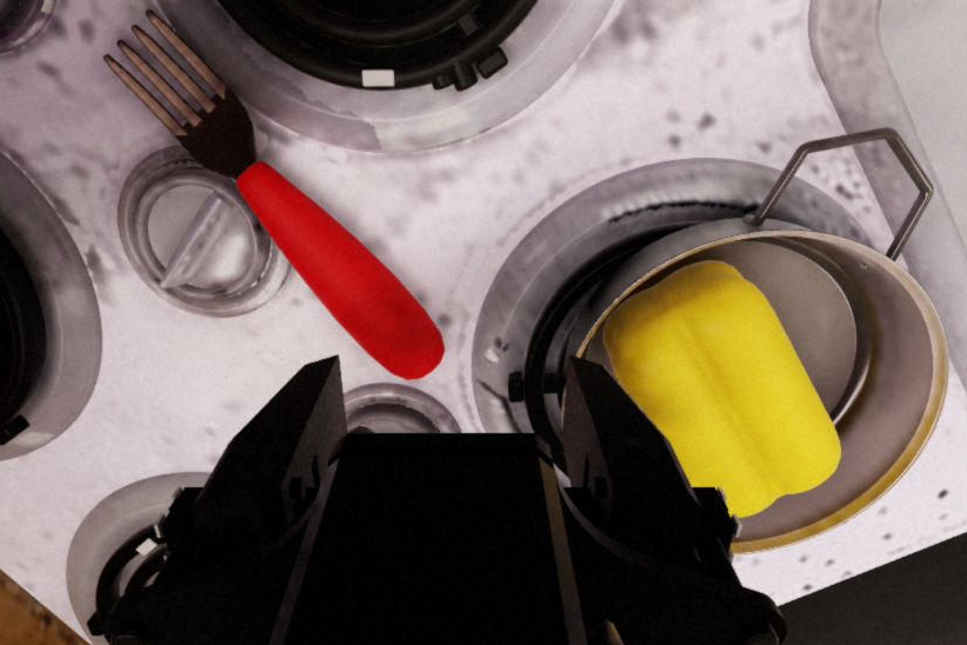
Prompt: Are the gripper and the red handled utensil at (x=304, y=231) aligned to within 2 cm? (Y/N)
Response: N.

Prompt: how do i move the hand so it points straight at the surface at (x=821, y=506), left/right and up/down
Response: 11.0 cm right and 4.6 cm down.

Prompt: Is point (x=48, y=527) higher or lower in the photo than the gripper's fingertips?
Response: Lower.

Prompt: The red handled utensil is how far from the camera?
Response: 18.0 cm.

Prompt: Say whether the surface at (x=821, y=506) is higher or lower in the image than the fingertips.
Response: Lower.

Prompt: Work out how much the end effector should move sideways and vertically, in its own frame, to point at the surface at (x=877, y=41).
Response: 11.1 cm right and 7.9 cm up.

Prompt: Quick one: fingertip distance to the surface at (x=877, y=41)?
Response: 14.5 cm.

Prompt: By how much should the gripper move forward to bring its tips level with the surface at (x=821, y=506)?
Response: 1.3 cm.

